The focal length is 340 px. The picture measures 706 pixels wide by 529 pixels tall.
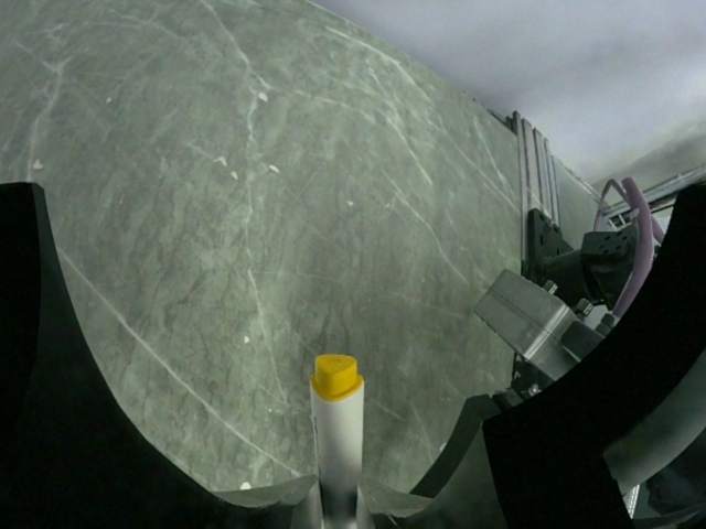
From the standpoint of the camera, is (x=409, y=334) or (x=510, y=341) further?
(x=409, y=334)

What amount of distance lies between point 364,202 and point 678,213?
273mm

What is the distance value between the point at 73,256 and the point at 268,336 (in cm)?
14.3

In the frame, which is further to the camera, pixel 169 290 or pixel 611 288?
pixel 611 288

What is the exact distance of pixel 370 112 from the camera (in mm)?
315

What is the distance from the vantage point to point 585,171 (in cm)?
55.6

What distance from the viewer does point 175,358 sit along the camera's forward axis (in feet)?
0.602

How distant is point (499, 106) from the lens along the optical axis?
0.486 metres

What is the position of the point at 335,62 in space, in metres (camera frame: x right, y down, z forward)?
(-0.018, -0.215, 0.318)

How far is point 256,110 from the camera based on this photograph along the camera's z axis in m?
0.258

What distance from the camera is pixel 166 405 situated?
0.172m

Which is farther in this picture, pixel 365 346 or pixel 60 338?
pixel 365 346

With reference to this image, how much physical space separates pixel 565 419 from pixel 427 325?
0.265 metres

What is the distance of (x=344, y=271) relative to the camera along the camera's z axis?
0.830ft

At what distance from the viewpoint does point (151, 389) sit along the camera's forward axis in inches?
6.74

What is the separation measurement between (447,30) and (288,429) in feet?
1.685

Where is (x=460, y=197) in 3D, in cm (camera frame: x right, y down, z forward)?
(11.2, -6.9, 33.7)
